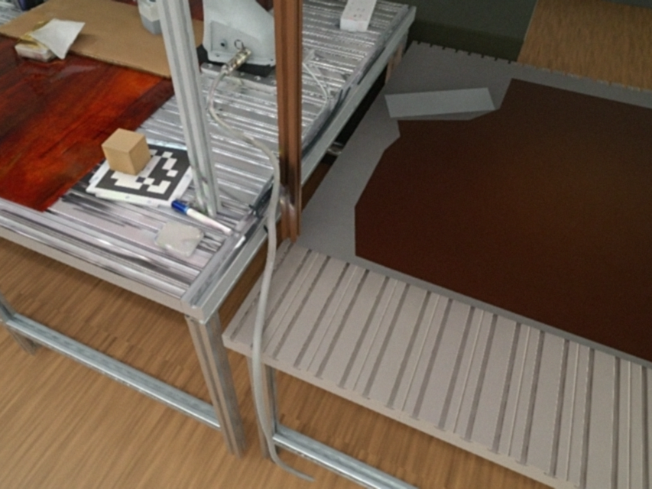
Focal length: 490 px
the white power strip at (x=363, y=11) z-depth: 1385 millimetres
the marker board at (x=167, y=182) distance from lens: 917 millimetres
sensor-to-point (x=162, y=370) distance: 1466 millimetres
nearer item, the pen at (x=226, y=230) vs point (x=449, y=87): the pen at (x=226, y=230)
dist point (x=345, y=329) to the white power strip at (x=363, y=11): 975 millimetres
